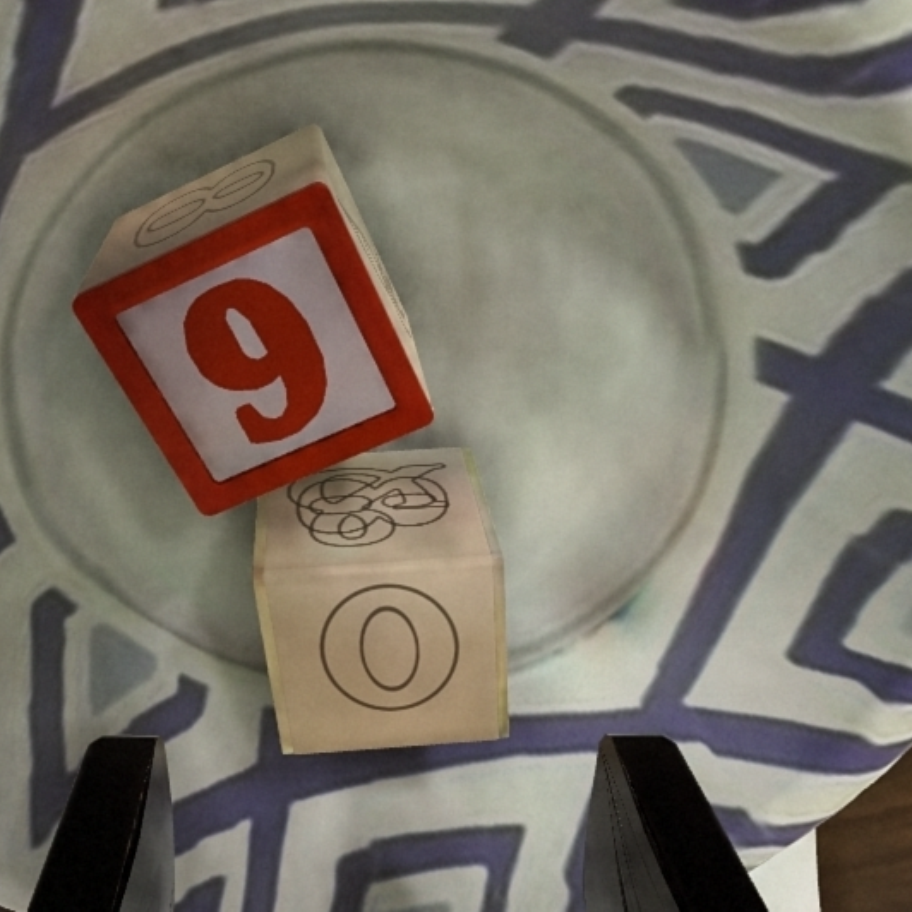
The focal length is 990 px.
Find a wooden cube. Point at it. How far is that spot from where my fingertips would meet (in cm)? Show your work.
Where the fingertips would meet: at (375, 809), depth ≈ 9.8 cm
Wooden cube: at (378, 551), depth ≈ 12.0 cm
Forward = object depth − fingertip depth = 12.0 − 9.8 = 2.2 cm
Right of the fingertips ≈ 0.1 cm
Down from the fingertips ≈ -2.3 cm
Straight-line distance = √(forward² + right² + down²) = √(2.2² + 0.1² + (-2.3)²) = 3.2 cm
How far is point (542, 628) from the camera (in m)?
0.159
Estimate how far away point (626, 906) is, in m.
0.083
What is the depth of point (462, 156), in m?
0.127
